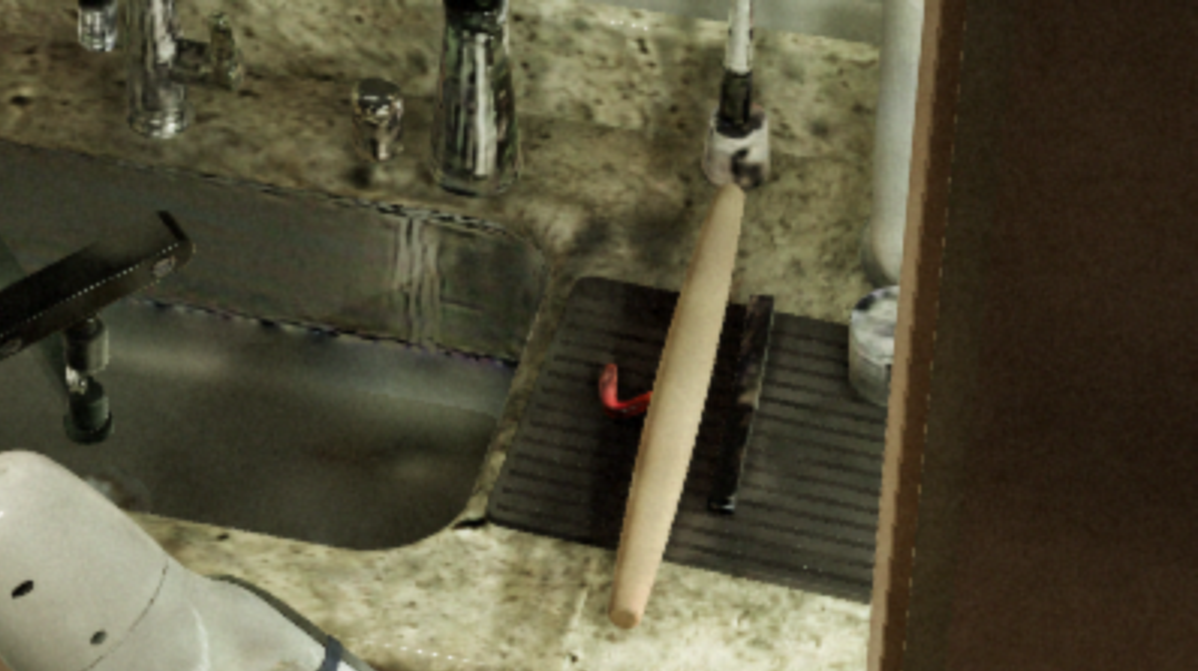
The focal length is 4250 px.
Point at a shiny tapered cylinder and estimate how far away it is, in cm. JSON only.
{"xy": [483, 145], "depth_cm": 346.0}
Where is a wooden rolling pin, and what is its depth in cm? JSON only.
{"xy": [687, 350], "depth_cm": 328.7}
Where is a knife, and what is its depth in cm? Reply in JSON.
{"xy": [738, 413], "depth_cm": 327.9}
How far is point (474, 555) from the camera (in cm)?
322.4
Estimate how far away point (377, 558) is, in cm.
322.3
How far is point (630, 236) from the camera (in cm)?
346.2
